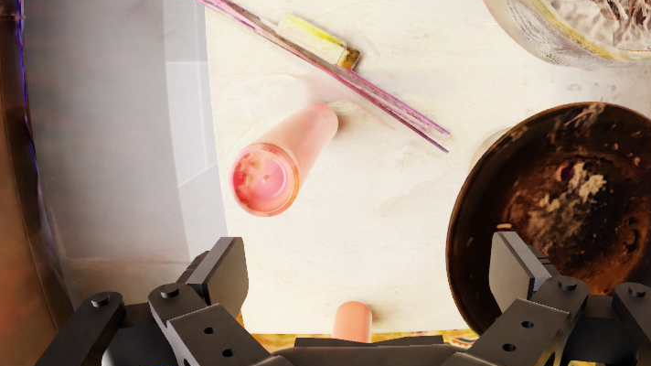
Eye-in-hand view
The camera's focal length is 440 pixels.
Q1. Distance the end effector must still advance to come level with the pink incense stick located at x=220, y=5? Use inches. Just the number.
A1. 9.7

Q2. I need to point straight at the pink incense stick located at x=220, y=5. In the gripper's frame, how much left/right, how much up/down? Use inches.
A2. left 5.1, up 4.9

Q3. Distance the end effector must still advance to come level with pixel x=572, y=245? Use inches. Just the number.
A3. 4.8

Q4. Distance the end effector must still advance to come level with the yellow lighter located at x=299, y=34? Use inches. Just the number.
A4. 9.5

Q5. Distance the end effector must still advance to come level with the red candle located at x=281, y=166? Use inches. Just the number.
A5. 2.8

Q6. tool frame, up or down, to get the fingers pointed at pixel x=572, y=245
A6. down

